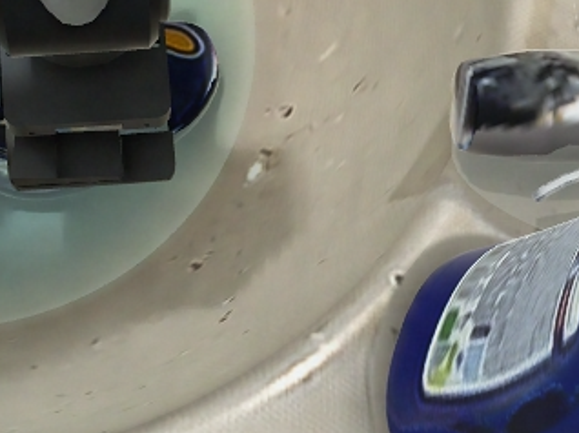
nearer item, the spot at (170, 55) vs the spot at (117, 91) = the spot at (117, 91)
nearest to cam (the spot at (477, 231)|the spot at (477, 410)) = the spot at (477, 410)
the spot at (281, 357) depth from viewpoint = 42.0cm
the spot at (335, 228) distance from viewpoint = 50.7cm
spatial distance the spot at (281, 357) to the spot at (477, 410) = 7.9cm
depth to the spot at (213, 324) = 51.0cm
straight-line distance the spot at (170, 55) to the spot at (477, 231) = 22.0cm
